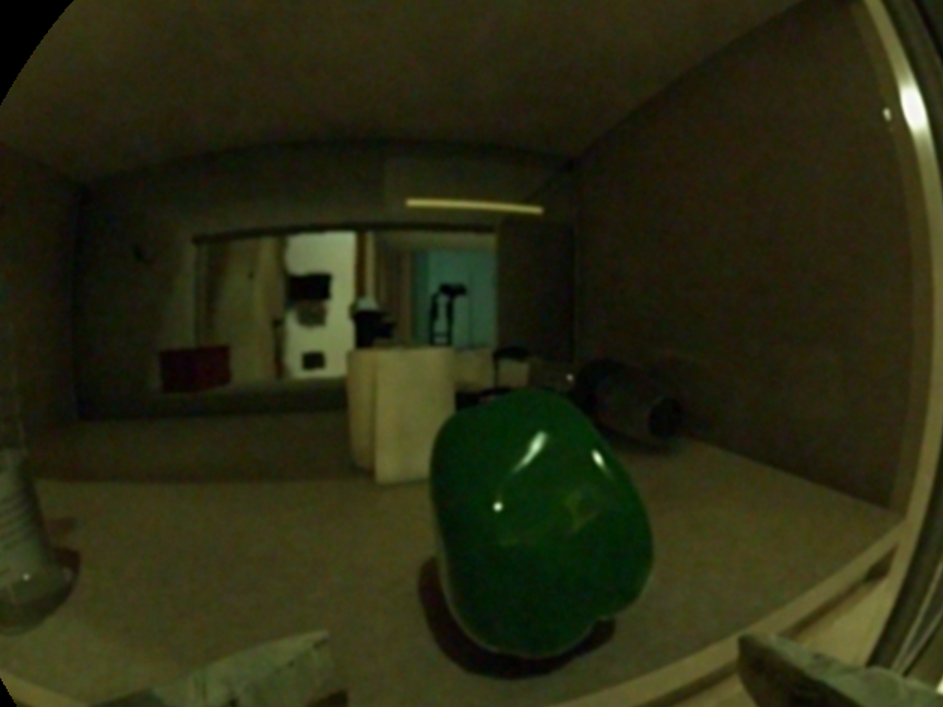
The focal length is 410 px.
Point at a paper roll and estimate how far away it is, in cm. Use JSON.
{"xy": [415, 404], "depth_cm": 30.7}
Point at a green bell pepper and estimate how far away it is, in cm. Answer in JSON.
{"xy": [514, 512], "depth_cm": 10.4}
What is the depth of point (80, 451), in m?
0.283
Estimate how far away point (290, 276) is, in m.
0.523
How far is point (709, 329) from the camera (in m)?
0.387
